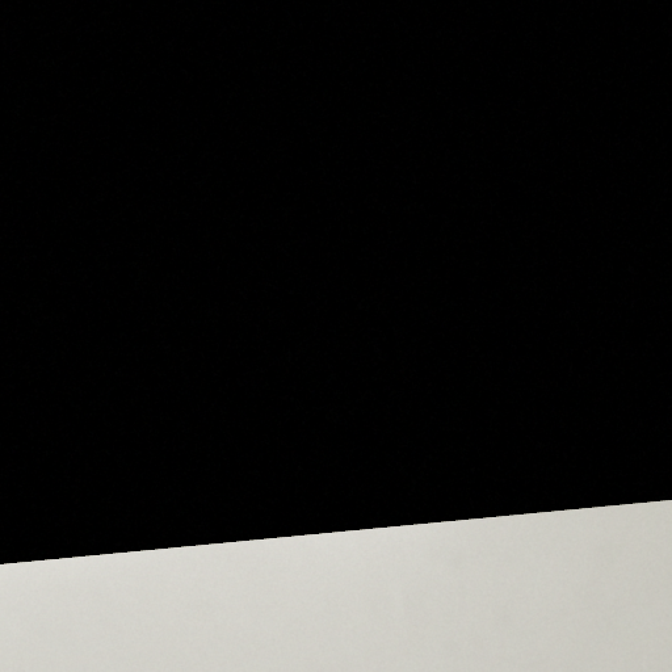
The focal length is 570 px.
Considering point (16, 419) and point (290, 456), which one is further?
point (290, 456)

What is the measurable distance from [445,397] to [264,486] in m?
0.486

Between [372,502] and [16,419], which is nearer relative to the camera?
[16,419]

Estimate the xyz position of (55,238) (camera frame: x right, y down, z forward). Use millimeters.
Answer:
(-320, -112, 651)

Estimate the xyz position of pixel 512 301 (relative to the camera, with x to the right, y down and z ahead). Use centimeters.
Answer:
(24.4, -4.8, 78.6)

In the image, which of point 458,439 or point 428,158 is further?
point 458,439

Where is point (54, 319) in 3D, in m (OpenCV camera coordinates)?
(-0.377, -0.022, 0.763)

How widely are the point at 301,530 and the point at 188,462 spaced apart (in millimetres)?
482

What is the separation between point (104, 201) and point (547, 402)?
31.14 inches

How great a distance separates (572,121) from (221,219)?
0.383m

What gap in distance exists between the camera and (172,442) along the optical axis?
1.059 metres

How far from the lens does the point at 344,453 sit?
1.134 m

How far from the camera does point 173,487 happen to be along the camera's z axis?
122.0 centimetres

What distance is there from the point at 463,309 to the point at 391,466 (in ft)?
1.684

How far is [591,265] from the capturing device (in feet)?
2.419

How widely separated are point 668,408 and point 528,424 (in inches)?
10.16

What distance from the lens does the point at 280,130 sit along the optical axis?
55.8 cm

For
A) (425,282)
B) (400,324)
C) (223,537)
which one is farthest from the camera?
(223,537)

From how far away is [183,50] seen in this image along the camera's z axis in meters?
0.491

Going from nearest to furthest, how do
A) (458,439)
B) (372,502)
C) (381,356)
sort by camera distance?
(381,356)
(458,439)
(372,502)

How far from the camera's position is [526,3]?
1.563 ft

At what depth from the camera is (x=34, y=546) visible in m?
1.465

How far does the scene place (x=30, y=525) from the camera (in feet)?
4.423
